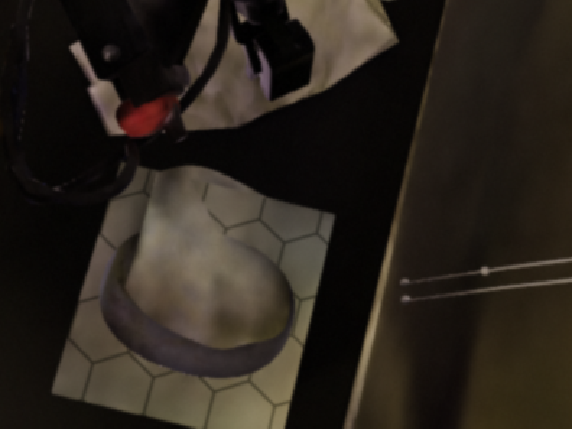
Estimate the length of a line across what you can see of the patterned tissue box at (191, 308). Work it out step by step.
Actual size ≈ 11.7 cm
Endpoints: (165, 419), (224, 174)
Size in pixels = √((224 - 165)² + (419 - 174)²) = 252 px
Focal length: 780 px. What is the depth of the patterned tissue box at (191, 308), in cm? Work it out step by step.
Distance = focal length × actual size / size in pixels = 780 × 11.7 / 252 = 36.2 cm
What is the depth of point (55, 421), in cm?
47.2
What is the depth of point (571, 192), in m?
0.522
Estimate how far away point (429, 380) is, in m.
0.732
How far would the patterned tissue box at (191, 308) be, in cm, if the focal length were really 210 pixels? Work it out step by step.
Distance = focal length × actual size / size in pixels = 210 × 11.7 / 252 = 9.8 cm
